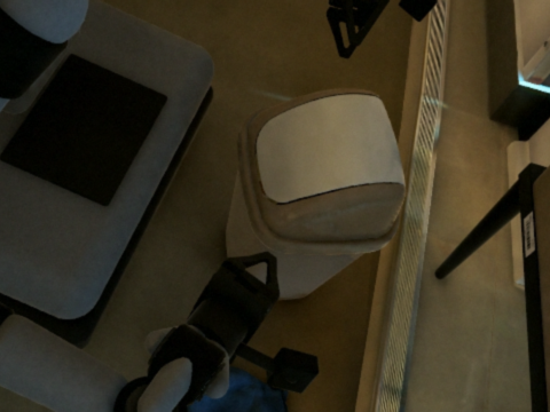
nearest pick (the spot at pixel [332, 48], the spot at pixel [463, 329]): The spot at pixel [463, 329].
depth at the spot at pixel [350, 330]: 119.3 centimeters.
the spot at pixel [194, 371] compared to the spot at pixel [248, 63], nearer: The spot at pixel [194, 371].
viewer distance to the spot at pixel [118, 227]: 96.9 centimeters.
